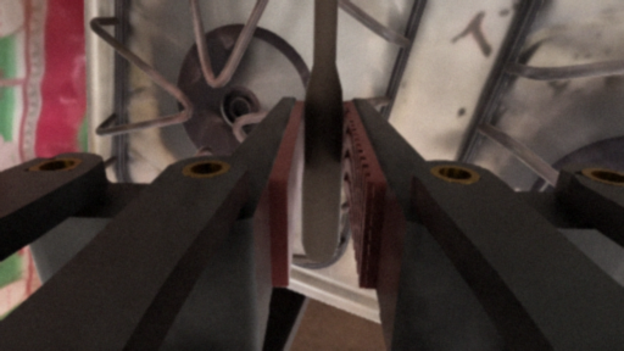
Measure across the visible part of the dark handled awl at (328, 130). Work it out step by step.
Physical span ≈ 1.2 cm
Edges: (304, 130), (342, 131)
Span in the image = sqrt((342 - 304)^2 + (131 - 130)^2) = 38 px
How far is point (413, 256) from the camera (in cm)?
4.6
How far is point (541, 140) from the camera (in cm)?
22.7
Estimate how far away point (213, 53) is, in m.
0.26
